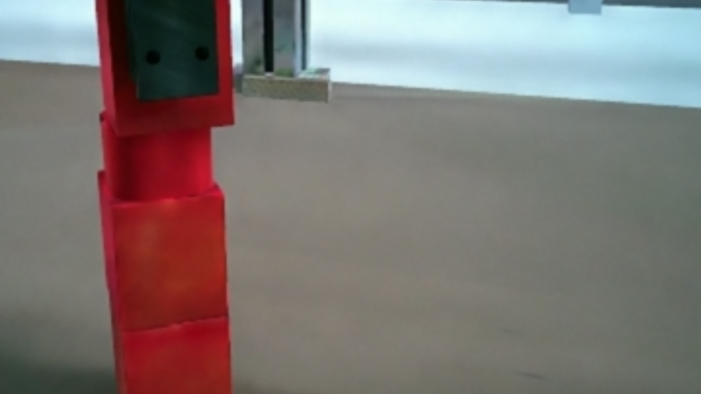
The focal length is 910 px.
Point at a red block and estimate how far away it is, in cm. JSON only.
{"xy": [149, 266], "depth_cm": 25.6}
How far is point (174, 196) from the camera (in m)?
0.252
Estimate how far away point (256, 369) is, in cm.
31.3
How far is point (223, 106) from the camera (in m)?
0.244
